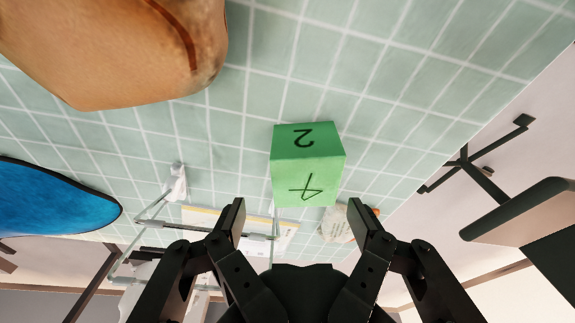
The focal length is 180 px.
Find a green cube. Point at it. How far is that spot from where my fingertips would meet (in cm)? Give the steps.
Where the fingertips would meet: pixel (296, 202), depth ≈ 15.9 cm
Green cube: pixel (301, 181), depth ≈ 17.9 cm
Ahead = object depth - fingertip depth = 17.9 - 15.9 = 2.0 cm
Right of the fingertips ≈ 0.6 cm
Down from the fingertips ≈ -1.6 cm
Total distance = sqrt(ahead^2 + right^2 + down^2) = sqrt(2.0^2 + 0.6^2 + (-1.6)^2) = 2.6 cm
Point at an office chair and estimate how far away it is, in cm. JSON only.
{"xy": [541, 223], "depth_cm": 78.5}
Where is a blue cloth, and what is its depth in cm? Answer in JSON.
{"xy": [45, 194], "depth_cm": 25.8}
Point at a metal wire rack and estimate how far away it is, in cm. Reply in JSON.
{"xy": [174, 192], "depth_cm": 24.0}
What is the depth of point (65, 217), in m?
0.266
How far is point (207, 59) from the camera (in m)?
0.121
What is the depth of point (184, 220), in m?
0.327
